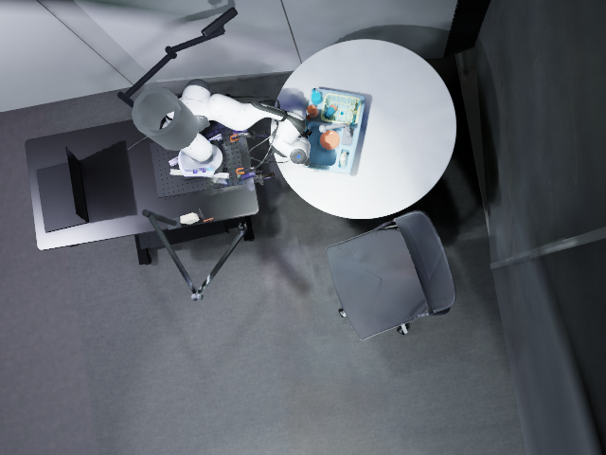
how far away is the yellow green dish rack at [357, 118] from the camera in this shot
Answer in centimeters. Approximately 285cm.
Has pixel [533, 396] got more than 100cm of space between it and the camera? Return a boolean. True
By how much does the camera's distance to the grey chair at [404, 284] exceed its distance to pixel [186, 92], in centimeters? Approximately 78cm.
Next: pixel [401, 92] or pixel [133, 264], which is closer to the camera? Pixel [401, 92].
